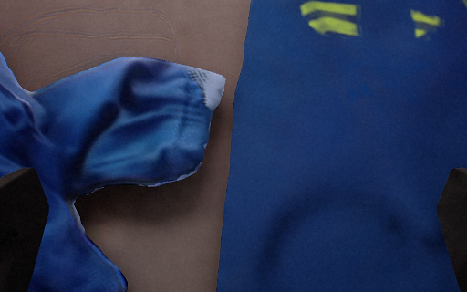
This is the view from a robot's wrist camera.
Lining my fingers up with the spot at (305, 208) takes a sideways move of 5.8 cm to the right.
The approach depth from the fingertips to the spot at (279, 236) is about 15.3 cm.
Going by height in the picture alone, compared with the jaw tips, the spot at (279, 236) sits lower.
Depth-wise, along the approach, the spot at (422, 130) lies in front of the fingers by 24.0 cm.
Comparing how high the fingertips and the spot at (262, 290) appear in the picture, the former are higher.
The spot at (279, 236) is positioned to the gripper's right.
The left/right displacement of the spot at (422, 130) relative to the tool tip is 17.2 cm to the right.
